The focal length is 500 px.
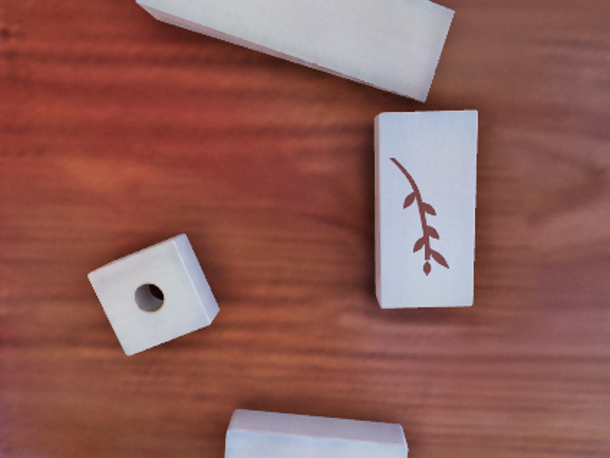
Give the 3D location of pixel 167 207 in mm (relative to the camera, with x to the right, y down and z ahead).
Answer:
(-47, -7, 172)

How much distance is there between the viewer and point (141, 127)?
0.168 metres

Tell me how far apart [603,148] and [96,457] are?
21.0 centimetres

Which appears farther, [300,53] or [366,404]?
[366,404]

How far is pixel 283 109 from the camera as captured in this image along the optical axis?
0.544 ft

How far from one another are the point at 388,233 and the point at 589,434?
0.110 m

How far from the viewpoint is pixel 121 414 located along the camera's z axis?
0.602 ft

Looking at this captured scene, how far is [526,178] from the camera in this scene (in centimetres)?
16.6

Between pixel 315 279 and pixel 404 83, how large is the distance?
0.071 meters

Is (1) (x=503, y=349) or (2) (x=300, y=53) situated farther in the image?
(1) (x=503, y=349)

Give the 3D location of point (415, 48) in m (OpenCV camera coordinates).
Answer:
(0.035, -0.057, 0.158)

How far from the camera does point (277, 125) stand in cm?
16.7

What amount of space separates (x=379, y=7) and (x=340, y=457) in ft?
0.476

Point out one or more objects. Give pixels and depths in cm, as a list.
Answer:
- long wooden block (343, 15): 15.3 cm
- small block (149, 328): 16.3 cm
- plain white rectangular block (293, 444): 16.7 cm

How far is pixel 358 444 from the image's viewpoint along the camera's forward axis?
16.6 centimetres

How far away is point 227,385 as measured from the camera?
180 mm

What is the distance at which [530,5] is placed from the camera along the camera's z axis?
0.520 ft
